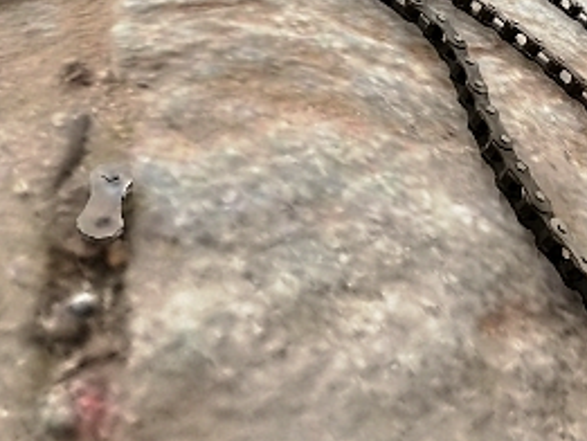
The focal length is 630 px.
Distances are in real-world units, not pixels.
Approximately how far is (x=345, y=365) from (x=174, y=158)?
67mm

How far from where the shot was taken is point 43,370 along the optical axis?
0.370ft

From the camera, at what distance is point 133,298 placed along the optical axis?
0.419 ft

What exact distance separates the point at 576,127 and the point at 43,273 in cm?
20.6

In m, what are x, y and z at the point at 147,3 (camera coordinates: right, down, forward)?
(-0.047, -0.074, 0.201)

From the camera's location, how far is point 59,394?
4.34 inches

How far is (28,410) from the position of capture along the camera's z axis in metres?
0.11

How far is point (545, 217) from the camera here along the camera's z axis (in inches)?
6.85

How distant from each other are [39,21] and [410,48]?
12.9 centimetres

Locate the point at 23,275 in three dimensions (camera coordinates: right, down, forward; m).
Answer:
(-0.057, 0.010, 0.125)

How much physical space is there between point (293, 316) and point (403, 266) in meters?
0.04

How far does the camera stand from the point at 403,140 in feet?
0.61

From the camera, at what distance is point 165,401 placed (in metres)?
0.12

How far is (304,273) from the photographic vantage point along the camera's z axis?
0.14 metres
